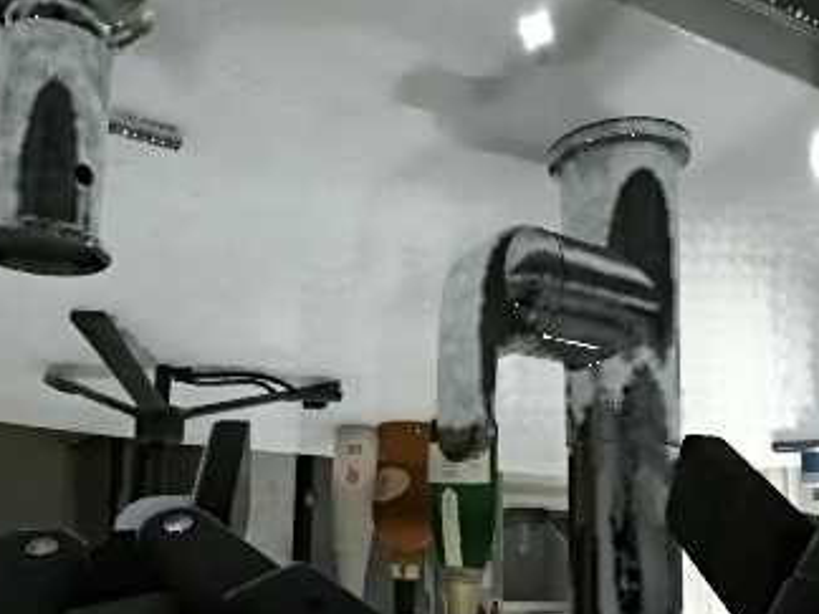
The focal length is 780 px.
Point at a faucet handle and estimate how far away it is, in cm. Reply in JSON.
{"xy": [499, 304], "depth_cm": 24.5}
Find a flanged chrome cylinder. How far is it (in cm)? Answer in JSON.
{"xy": [36, 226], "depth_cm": 19.2}
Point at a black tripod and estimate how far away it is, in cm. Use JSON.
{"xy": [155, 423], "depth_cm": 69.7}
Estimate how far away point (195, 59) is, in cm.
24.9
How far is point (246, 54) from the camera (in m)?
0.245
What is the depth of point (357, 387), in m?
0.815
